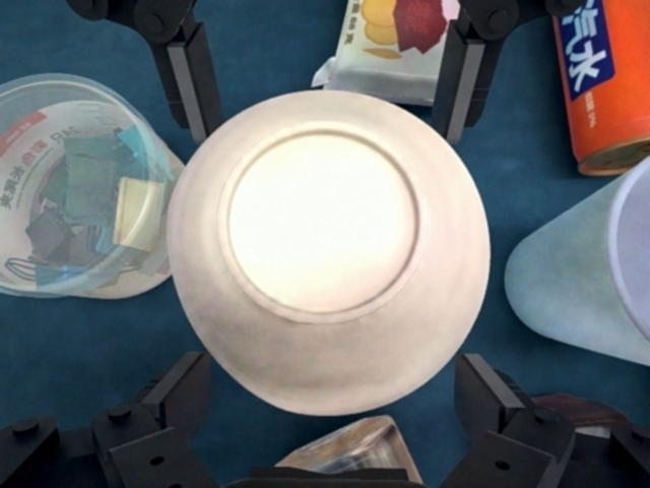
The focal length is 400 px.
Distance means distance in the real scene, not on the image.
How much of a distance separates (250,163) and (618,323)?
0.130 metres

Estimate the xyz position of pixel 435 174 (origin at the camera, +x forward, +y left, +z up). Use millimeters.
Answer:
(108, -30, 19)

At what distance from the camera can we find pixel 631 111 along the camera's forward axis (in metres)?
0.191

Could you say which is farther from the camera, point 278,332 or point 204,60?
point 204,60

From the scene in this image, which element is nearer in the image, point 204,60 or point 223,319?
point 223,319

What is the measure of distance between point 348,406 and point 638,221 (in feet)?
0.562

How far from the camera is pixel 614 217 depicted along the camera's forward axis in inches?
5.08

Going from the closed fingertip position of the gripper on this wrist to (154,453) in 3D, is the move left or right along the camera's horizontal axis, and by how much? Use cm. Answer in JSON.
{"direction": "left", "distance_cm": 3.4}

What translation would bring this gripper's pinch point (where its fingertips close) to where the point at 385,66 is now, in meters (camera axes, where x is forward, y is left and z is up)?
(0.072, -0.030, 0.143)

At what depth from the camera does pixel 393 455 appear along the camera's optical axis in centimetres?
17.2

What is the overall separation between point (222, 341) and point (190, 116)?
0.083 metres

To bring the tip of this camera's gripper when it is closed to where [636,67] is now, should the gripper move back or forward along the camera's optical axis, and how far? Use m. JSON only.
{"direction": "forward", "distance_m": 0.045}

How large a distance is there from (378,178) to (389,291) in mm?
30

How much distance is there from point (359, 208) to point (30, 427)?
0.090 m

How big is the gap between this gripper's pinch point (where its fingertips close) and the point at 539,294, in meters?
0.104

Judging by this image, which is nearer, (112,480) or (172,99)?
(112,480)

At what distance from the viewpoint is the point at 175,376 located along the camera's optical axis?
119mm

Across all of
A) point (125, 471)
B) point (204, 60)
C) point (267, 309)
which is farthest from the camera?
point (204, 60)

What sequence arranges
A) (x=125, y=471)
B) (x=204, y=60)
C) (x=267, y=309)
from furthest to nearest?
(x=204, y=60) → (x=267, y=309) → (x=125, y=471)

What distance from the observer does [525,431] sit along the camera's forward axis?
0.293ft

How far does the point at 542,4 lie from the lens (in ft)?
0.382

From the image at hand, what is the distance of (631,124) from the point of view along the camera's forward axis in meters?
0.191

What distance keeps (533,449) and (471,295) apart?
4.4cm

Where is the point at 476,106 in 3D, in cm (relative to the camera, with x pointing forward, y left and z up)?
(14.2, -5.4, 4.9)

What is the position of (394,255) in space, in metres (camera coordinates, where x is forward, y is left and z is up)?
(0.101, -0.018, -0.003)

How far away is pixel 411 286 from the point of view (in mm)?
101

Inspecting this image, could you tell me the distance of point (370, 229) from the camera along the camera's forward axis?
103 millimetres
